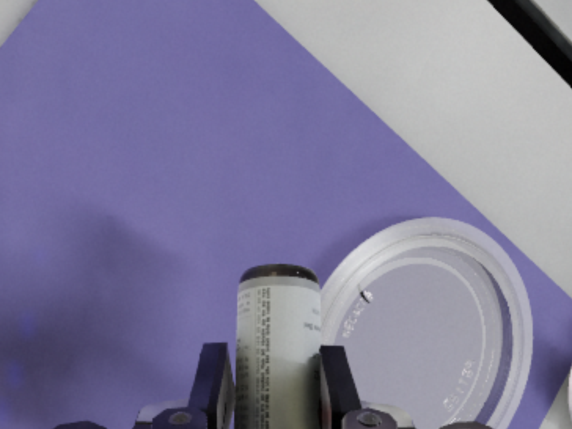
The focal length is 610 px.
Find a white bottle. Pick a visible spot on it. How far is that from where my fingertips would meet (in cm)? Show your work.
Where the fingertips would meet: at (277, 378), depth ≈ 17.5 cm
White bottle: at (288, 315), depth ≈ 16.6 cm
Ahead = object depth - fingertip depth = 16.6 - 17.5 = -0.9 cm
Right of the fingertips ≈ 0.3 cm
Down from the fingertips ≈ -2.0 cm
Distance = √(ahead² + right² + down²) = √((-0.9)² + 0.3² + (-2.0)²) = 2.2 cm
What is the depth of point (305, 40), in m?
0.26
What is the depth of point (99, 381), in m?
0.24
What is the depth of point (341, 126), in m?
0.27
